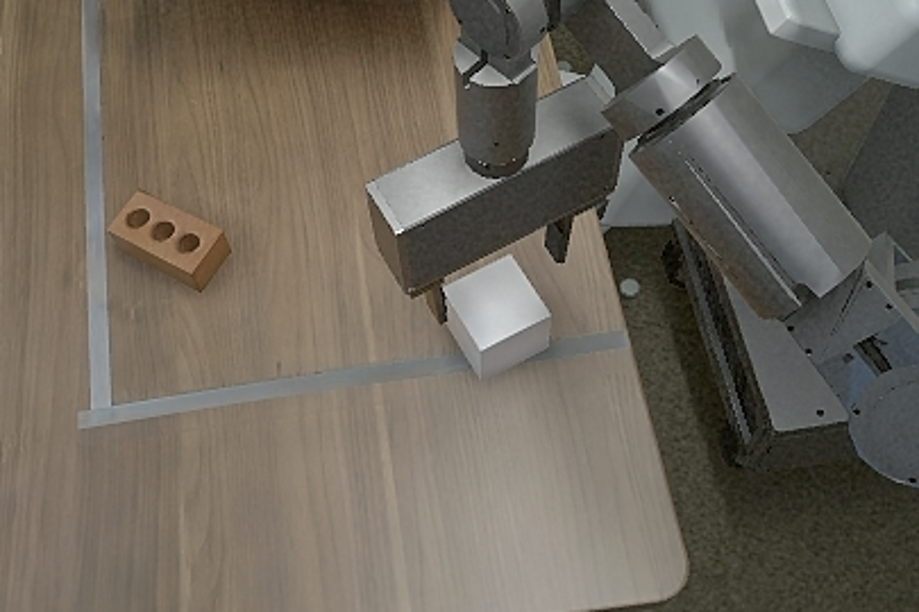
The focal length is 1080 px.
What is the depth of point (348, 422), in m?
0.91
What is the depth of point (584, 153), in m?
0.68
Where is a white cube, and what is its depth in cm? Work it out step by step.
Position in the image: (507, 300)
Endpoints: (474, 272), (520, 362)
Apparent size = sqrt((520 - 474)**2 + (362 - 272)**2) = 101 px
True size ~ 8.9 cm
Distance = focal length * true size / apparent size = 1080 * 8.9 / 101 = 95.2 cm
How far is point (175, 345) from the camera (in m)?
0.97
